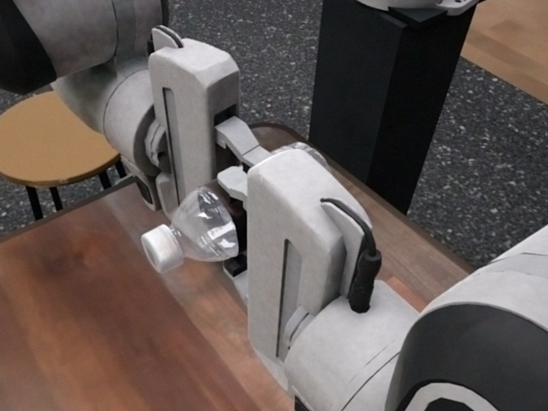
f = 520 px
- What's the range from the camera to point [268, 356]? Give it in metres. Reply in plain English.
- The distance from the camera to point [268, 356] comes out to 0.409m.
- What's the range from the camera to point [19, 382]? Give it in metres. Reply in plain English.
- The distance from the camera to point [19, 382] comes out to 0.466m.
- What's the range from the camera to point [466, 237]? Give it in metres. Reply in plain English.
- The distance from the camera to point [466, 237] comes out to 1.547m.
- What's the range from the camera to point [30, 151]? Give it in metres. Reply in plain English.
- The distance from the camera to point [30, 151] comes out to 1.077m.
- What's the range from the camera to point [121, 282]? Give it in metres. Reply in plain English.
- The distance from the camera to point [121, 282] comes out to 0.555m.
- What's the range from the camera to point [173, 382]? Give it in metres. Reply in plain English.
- The distance from the camera to point [173, 382] comes out to 0.475m.
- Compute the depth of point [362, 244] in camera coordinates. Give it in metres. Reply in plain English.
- The distance between the lens and point [362, 244] is 0.268m.
